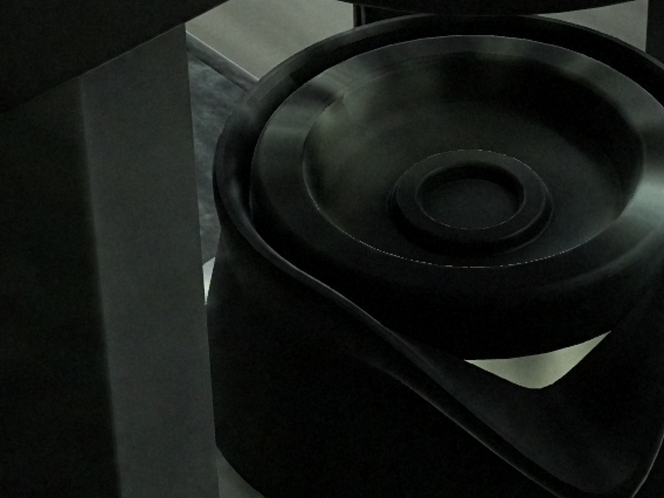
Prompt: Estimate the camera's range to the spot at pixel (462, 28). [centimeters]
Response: ~53.7 centimetres

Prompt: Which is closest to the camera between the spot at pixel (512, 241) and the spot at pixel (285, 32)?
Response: the spot at pixel (512, 241)

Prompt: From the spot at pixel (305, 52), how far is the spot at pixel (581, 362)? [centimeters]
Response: ~8.2 centimetres

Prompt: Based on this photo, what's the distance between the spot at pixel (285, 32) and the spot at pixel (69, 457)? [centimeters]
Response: ~208.5 centimetres

